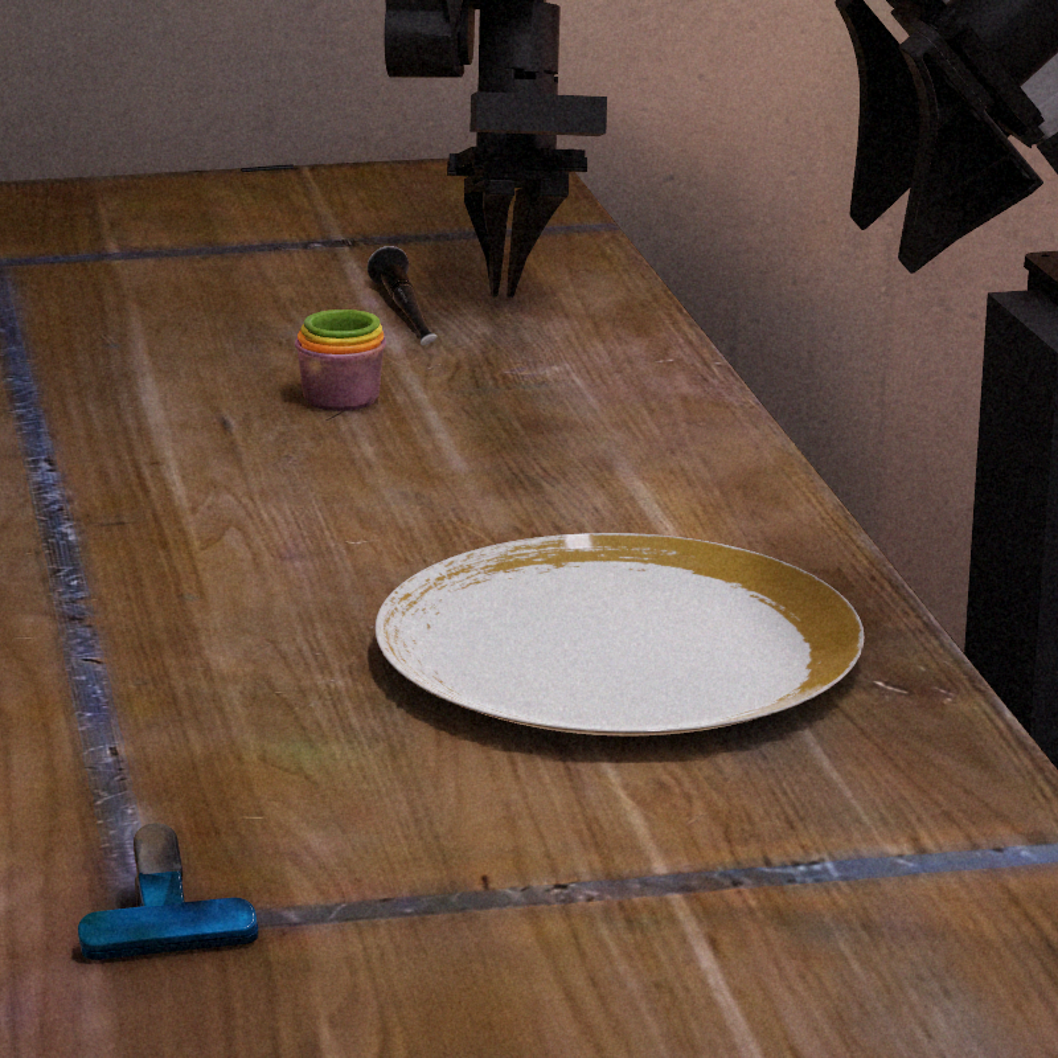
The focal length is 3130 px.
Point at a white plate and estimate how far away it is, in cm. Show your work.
Location: (725, 643)
Edges: (375, 634), (863, 634)
Size in the image = 863 - 375 = 488 px
Actual size ≈ 26.2 cm
Depth = focal length × actual size / size in the image = 3130 × 26.2 / 488 = 168.0 cm
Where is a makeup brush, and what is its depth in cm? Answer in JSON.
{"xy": [390, 270], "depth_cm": 227.1}
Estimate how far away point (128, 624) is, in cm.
173.6
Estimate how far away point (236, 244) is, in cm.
240.5
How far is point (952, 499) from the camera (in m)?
2.81
